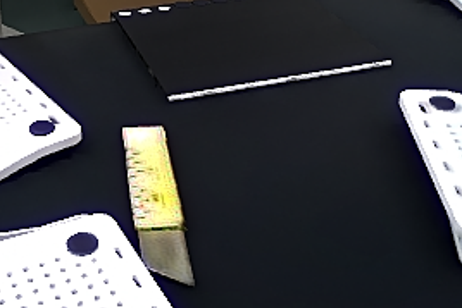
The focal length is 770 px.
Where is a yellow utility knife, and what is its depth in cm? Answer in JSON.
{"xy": [164, 240], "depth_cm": 29.2}
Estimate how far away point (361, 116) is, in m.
0.375
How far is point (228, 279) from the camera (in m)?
0.276
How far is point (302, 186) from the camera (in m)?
0.325
